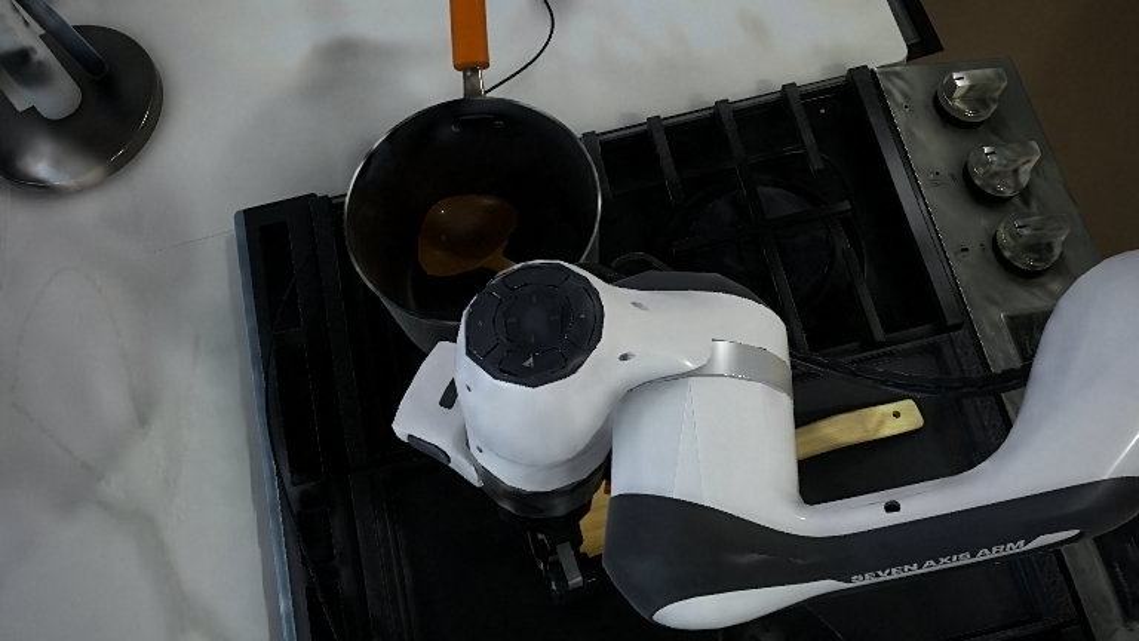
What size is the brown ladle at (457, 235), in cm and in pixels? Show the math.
Actual span ≈ 7.8 cm
Endpoints: (420, 235), (512, 235)
Span in the image = 512 - 420 = 92 px
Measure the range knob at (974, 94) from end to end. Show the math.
Actual span ≈ 5.2 cm
Endpoints: (937, 94), (998, 94)
Span in the image = 998 - 937 = 61 px
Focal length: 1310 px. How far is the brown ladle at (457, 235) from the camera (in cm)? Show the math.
Distance from the camera = focal length × actual span / span in the image = 1310 × 7.8 / 92 = 111.1 cm
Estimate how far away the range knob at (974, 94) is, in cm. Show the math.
Distance from the camera = focal length × actual span / span in the image = 1310 × 5.2 / 61 = 111.7 cm
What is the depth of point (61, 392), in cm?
111.2
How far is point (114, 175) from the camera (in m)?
1.199
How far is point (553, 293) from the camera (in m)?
0.641
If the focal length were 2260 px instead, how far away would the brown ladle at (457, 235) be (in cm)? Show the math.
Distance from the camera = focal length × actual span / span in the image = 2260 × 7.8 / 92 = 191.6 cm
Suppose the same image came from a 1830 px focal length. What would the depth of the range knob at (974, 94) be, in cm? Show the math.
Distance from the camera = focal length × actual span / span in the image = 1830 × 5.2 / 61 = 156.0 cm
